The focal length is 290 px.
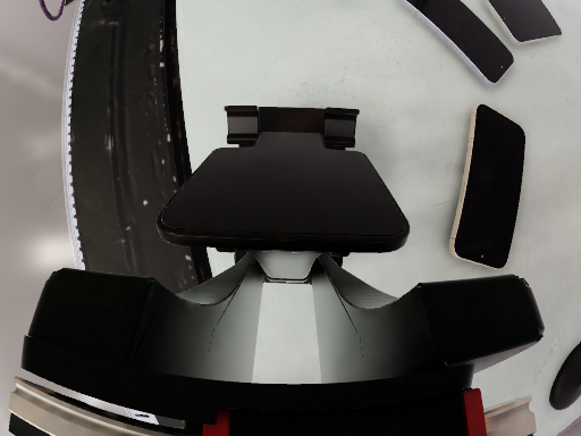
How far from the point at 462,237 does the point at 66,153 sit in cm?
38.5

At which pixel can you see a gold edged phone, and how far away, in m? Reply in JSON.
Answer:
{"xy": [488, 147], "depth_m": 0.211}

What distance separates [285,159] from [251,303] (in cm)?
5.6

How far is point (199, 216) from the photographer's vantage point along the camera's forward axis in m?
0.07

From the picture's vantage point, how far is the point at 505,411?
0.082 ft

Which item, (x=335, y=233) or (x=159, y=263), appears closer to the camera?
(x=335, y=233)

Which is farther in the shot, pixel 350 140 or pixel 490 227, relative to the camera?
pixel 490 227

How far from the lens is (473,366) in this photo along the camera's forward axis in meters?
0.03

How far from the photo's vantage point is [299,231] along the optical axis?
6.2 cm

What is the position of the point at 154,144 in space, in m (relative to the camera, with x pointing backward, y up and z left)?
(-0.221, 0.063, 0.116)

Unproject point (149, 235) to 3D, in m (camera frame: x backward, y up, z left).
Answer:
(-0.221, -0.015, 0.119)

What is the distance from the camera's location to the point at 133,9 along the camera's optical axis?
221 mm

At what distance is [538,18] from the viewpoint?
20.7 cm

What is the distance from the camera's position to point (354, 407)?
0.02 meters

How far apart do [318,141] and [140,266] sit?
0.19 m

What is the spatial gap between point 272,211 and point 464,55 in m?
0.27

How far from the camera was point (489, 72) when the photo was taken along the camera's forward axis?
20.8cm

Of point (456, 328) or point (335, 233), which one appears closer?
point (456, 328)

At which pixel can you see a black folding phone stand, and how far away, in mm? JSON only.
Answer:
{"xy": [308, 211], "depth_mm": 69}
